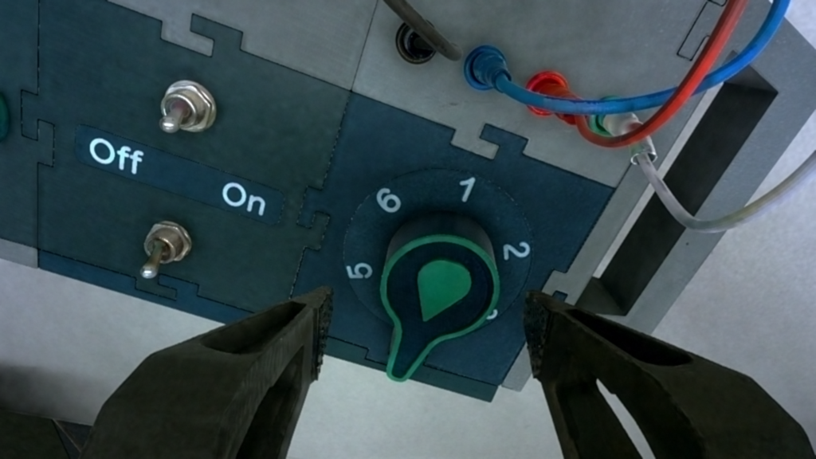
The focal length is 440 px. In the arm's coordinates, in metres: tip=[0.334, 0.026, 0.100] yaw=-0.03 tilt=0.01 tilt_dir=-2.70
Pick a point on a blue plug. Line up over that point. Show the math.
Blue plug: at (492, 61)
Where the gripper would land: (427, 293)
Gap right in the picture ≈ 0.014 m
Gap up in the picture ≈ 0.076 m
Picture right, in the arm's axes = (cos(yaw), sin(yaw)) = (cos(-0.03), sin(-0.03)) = (1.000, -0.030)
Picture up, in the arm's axes = (-sin(yaw), cos(yaw)) = (0.030, 1.000)
Move = gap right * picture right + gap up * picture up = 0.014 * (1.000, -0.030) + 0.076 * (0.030, 1.000) = (0.016, 0.076) m
New position = tip + move = (0.334, 0.026) + (0.016, 0.076) = (0.350, 0.102) m
Distance to move = sqrt(0.016^2 + 0.076^2) = 0.078 m
Lined up already (within 0.02 m)? 0.078 >= 0.02, so no
